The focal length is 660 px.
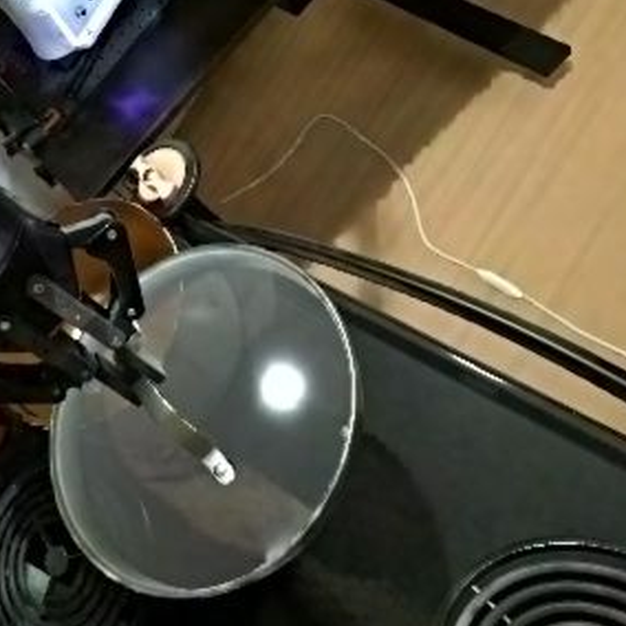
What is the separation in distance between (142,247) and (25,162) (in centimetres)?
99.5

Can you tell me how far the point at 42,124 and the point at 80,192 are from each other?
159mm

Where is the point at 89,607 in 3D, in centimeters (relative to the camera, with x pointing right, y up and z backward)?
(-22.2, -28.7, -62.0)

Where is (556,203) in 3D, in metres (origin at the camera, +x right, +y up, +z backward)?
(0.495, 0.242, -1.598)

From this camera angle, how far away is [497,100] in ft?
5.635

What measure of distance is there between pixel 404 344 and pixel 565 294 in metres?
0.999

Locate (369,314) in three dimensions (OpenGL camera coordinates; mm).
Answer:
(42, 1, -644)

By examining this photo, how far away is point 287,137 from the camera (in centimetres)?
186.9

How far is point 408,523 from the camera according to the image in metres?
0.585

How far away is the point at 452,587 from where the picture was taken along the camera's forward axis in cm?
56.1

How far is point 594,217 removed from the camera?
156.7cm

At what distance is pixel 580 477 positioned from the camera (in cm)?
56.4

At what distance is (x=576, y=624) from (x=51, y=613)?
17.94 inches

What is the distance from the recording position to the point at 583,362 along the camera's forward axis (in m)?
0.650

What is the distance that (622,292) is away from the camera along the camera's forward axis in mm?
1505

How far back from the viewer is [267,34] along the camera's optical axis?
6.599 ft
